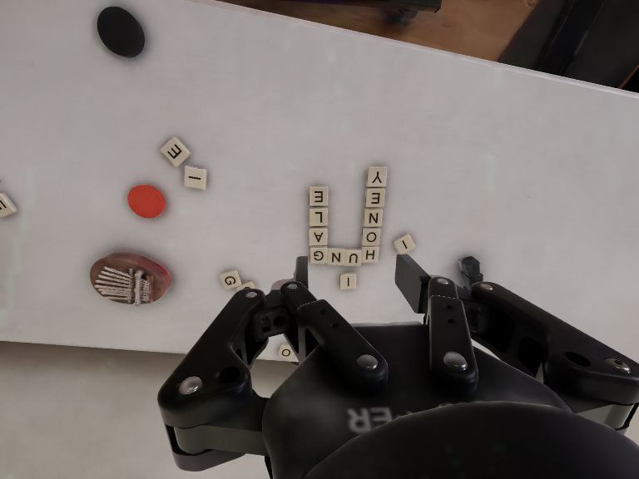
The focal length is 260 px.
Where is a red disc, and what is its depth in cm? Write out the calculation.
Pixel: (149, 197)
Edge pixels: (128, 201), (165, 201)
Size in pixels = 165 − 128 = 37 px
Physical size ≈ 3.4 cm
Depth = focal length × physical size ÷ size in pixels = 260 × 3.4 ÷ 37 = 23.9 cm
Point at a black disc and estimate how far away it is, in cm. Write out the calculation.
Pixel: (121, 42)
Edge pixels: (106, 46), (135, 17)
Size in pixels = √((135 − 106)² + (46 − 17)²) = 41 px
Physical size ≈ 3.3 cm
Depth = focal length × physical size ÷ size in pixels = 260 × 3.3 ÷ 41 = 20.9 cm
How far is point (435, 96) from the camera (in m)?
0.239
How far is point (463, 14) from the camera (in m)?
0.735
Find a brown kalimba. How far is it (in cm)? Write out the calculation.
Pixel: (121, 276)
Edge pixels: (123, 303), (136, 253)
Size in pixels = √((136 − 123)² + (303 − 253)²) = 52 px
Physical size ≈ 5.4 cm
Depth = focal length × physical size ÷ size in pixels = 260 × 5.4 ÷ 52 = 27.0 cm
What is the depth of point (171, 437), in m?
0.072
